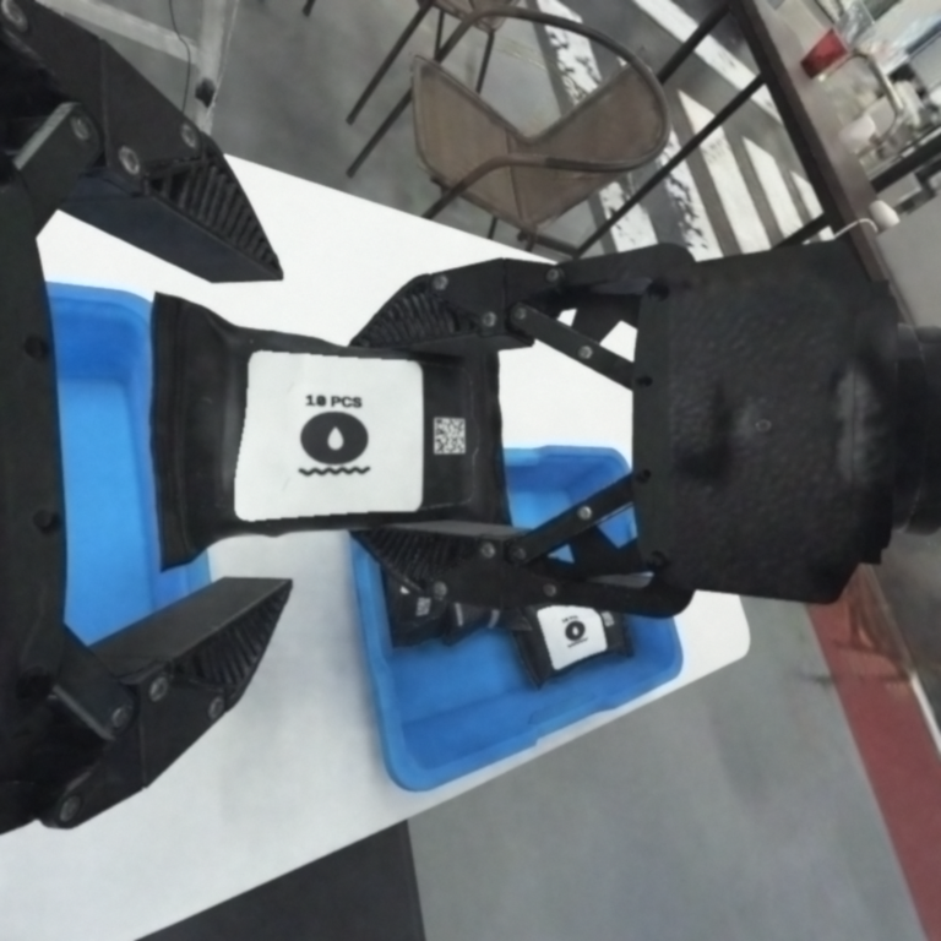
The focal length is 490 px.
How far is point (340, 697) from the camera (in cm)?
37.2
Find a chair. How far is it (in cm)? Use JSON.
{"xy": [536, 169], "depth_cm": 143.7}
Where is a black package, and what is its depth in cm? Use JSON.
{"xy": [250, 463], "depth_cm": 15.9}
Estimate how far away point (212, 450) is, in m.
0.160
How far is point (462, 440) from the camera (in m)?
0.191
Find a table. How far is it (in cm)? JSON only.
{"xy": [842, 170], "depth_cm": 110.8}
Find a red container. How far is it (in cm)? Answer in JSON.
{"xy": [833, 49], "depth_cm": 121.4}
